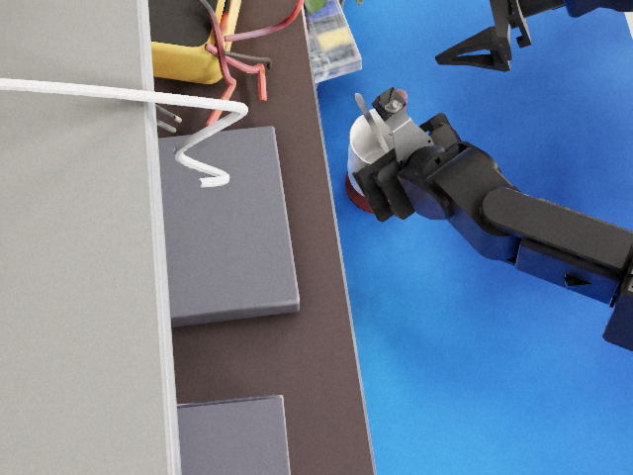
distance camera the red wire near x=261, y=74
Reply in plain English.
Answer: The red wire near x=261, y=74 sits about 32 inches away.
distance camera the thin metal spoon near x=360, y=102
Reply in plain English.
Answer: The thin metal spoon near x=360, y=102 sits about 47 inches away.
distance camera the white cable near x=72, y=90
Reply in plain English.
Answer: The white cable near x=72, y=90 sits about 21 inches away.
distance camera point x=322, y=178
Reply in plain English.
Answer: Point x=322, y=178 sits about 31 inches away.
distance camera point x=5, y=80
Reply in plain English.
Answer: Point x=5, y=80 sits about 21 inches away.
